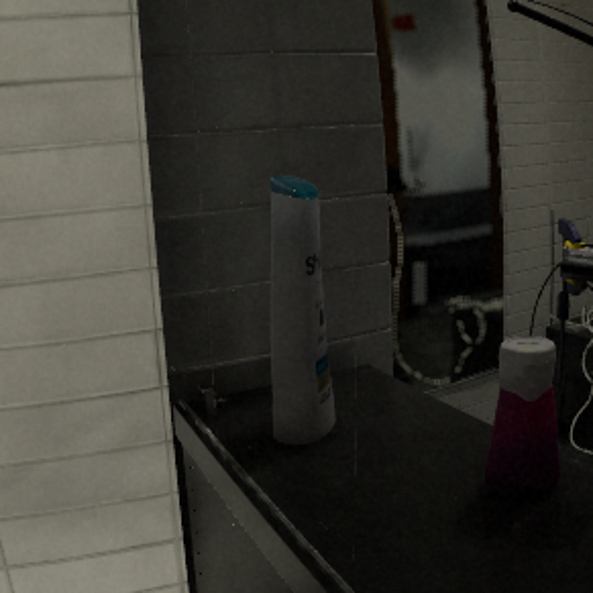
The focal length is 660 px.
camera-to-point (481, 538) distance ... 387 millimeters
3D distance between point (217, 231) and the white shampoo bottle at (312, 382) ... 183 millimeters
point (94, 508) distance to camera ... 785 millimeters
the white shampoo bottle at (312, 382) range from camera ... 530 millimeters
less depth (the pink bottle at (532, 433) vs point (223, 567)) ... the pink bottle at (532, 433)
point (206, 567) depth (from camera) ... 632 millimeters
distance between point (94, 508) and the pink bottle at (532, 433) ... 571 millimeters
sensor-to-point (33, 25) distance ... 646 millimeters
